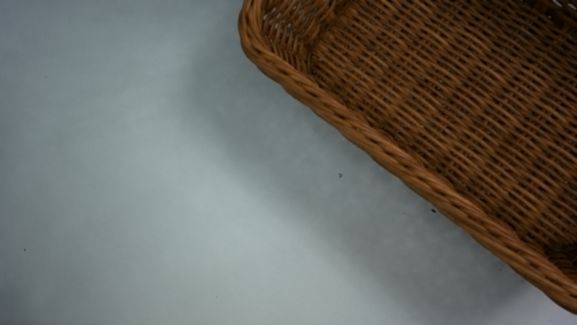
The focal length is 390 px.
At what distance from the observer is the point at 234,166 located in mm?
325

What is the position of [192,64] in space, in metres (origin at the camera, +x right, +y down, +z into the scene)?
(-0.085, -0.087, 0.347)

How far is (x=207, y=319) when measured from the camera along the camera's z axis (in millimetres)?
310

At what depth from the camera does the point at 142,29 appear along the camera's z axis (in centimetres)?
36.3

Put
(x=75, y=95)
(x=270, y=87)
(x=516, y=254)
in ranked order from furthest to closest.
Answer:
1. (x=75, y=95)
2. (x=270, y=87)
3. (x=516, y=254)

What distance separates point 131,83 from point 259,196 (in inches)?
6.31

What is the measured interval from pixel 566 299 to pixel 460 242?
0.083 meters

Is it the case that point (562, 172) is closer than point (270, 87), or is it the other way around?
point (562, 172)

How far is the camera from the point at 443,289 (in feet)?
0.920

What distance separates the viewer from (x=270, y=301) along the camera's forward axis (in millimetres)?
303

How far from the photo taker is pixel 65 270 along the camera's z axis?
34.1 cm

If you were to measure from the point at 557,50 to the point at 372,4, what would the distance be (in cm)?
13.8

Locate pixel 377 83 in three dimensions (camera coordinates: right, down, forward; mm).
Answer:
(69, -61, 302)

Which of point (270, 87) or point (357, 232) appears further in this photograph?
point (270, 87)

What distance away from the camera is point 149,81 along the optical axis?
35.3cm

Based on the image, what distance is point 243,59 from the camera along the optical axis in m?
0.338

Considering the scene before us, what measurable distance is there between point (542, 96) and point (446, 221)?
0.363 feet
